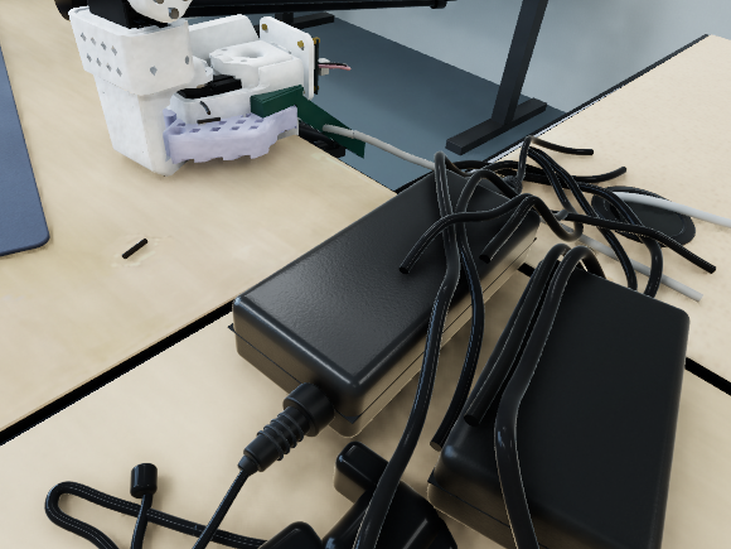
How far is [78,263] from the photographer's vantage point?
0.809ft

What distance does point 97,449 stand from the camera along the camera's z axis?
0.18 meters

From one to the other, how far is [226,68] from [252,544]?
261mm

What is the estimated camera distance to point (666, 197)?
0.35 metres

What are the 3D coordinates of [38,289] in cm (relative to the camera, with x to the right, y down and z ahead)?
(-14.1, 0.7, 23.2)

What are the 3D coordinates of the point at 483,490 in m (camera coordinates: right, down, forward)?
(0.034, 0.062, 0.152)

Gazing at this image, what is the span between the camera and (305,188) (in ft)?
1.02

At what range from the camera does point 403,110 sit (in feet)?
7.06

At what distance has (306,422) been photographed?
173 mm

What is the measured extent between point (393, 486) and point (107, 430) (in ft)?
0.34

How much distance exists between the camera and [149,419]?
190mm

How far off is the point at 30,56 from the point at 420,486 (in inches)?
16.79

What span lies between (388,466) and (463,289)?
81mm

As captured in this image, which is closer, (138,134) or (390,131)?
(138,134)

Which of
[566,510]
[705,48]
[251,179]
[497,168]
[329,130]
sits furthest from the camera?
[705,48]

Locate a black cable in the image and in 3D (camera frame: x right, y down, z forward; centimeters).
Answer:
[514, 399], at (4.5, 3.7, 15.8)

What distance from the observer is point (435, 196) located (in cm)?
25.7

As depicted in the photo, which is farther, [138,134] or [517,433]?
[138,134]
